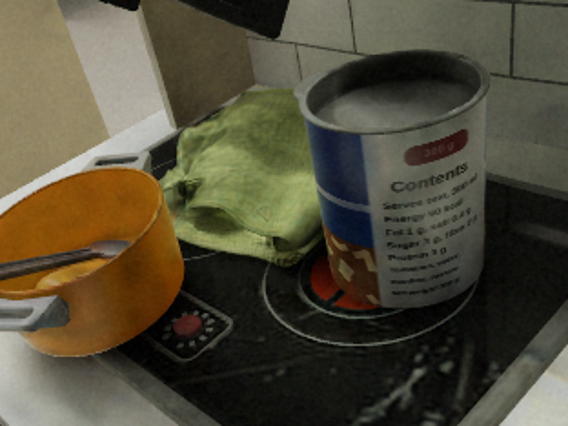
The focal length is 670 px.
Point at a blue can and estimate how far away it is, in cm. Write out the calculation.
Position in the image: (395, 259)
Opposite edges: (322, 218), (485, 195)
Size in the image = √((485 − 322)² + (218 − 195)²) = 165 px
Physical size ≈ 6.0 cm
Distance = focal length × physical size ÷ size in the image = 670 × 6.0 ÷ 165 = 24.4 cm
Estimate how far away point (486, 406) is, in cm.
21.9
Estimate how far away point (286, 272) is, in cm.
29.8
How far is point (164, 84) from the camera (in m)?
0.434
